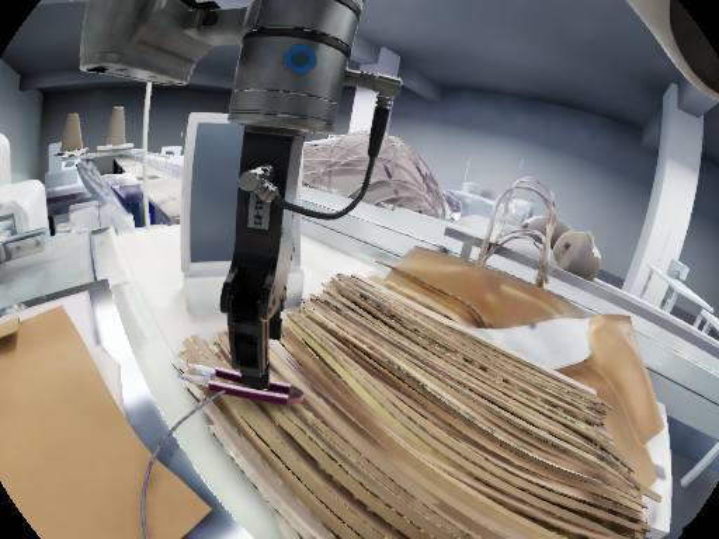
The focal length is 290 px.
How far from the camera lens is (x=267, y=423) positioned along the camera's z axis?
191mm

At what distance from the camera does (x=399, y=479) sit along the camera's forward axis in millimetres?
161

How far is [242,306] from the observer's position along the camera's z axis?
0.460 ft

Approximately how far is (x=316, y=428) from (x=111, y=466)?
0.156m

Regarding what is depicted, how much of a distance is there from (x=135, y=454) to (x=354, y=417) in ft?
0.553

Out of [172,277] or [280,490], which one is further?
[172,277]

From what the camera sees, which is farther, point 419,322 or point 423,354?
point 419,322

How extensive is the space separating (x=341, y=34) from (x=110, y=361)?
11.67 inches

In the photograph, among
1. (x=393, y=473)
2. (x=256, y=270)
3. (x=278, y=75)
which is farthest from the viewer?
(x=393, y=473)

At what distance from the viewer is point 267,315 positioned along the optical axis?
0.413ft

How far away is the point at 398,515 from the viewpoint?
136 mm

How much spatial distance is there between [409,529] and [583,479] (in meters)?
0.167

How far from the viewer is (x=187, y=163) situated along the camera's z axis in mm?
275

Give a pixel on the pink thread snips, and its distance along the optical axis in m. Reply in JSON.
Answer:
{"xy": [282, 400], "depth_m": 0.203}

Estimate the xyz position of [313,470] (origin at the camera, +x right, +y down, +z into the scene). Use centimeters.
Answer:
(-3.1, 13.8, 16.2)

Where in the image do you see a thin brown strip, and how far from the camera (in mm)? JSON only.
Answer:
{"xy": [516, 507], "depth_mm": 135}

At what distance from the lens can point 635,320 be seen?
0.544 m

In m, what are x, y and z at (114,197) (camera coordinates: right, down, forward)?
(-0.679, -0.200, 0.575)

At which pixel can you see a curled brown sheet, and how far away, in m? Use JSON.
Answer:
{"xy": [628, 374], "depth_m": 0.327}

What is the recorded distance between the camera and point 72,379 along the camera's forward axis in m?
0.136
